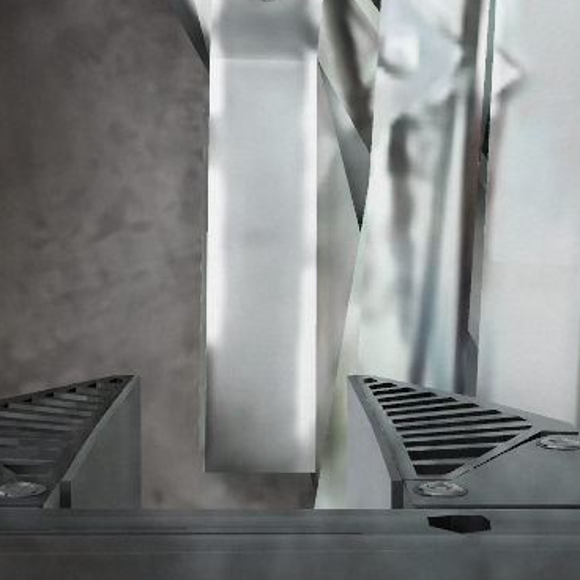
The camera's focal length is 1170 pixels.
1. in gripper frame, up/down to the surface at (x=95, y=183)?
Roughly 1.8 inches up.
2. Follow the gripper's pointing line: does it get within 0.94 inches of the loose strip at (x=432, y=240)? True or false?
false
3. How far must the jaws travel forward to reach the level of the bent silver strip at (x=278, y=353)?
I'd say 0.5 inches.
4. On which side, left or right, of the fingers is the surface at (x=95, y=183)?
Left, I think.
